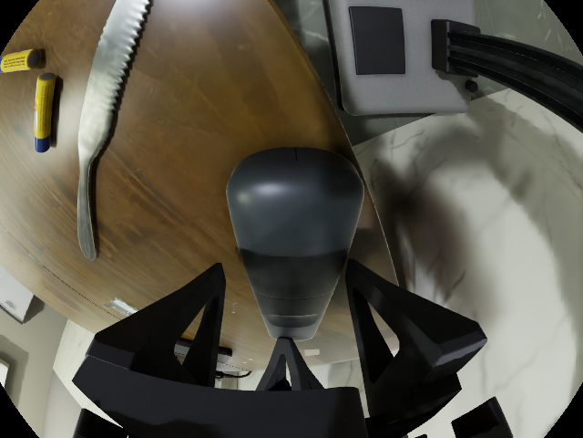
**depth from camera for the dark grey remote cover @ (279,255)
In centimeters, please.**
Approx. 9.2 centimeters

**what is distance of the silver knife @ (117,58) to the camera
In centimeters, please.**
Approx. 5.3 centimeters

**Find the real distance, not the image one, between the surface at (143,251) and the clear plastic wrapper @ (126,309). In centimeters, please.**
Approx. 15.9 centimeters

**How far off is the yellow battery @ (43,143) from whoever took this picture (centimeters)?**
Approx. 6.4 centimeters

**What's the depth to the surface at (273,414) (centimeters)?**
Approx. 3.3 centimeters

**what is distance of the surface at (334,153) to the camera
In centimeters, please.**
Approx. 8.6 centimeters

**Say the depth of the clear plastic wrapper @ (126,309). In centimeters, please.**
Approx. 21.7 centimeters

